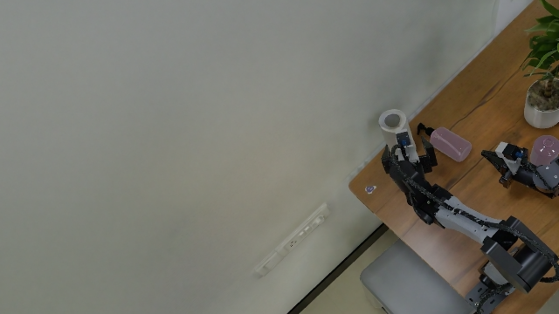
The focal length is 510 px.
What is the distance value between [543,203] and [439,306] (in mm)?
463

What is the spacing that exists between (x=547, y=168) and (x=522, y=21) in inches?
24.77

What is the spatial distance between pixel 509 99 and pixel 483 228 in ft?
2.168

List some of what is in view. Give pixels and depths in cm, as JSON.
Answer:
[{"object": "pink bottle", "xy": [450, 146], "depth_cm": 145.6}, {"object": "potted plant", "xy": [538, 102], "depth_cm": 139.0}]

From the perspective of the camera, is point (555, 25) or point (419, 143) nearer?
point (555, 25)

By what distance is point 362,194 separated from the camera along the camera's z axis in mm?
1560

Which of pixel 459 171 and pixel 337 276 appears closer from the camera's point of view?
pixel 459 171

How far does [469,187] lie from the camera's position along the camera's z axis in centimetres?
146.6

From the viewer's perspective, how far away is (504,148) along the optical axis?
1244 mm

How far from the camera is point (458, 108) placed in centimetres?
156.5

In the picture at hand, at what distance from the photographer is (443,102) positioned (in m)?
1.588

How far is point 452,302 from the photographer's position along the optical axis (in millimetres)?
1608

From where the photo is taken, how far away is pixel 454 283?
54.45 inches

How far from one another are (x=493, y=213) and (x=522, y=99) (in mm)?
359

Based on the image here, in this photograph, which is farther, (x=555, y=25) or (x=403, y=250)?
(x=403, y=250)

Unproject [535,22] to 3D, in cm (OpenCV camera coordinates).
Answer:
(79.4, -41.8, 158.9)

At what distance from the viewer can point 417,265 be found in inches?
66.32

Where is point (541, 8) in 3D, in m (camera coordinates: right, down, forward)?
(0.817, -0.465, 1.601)
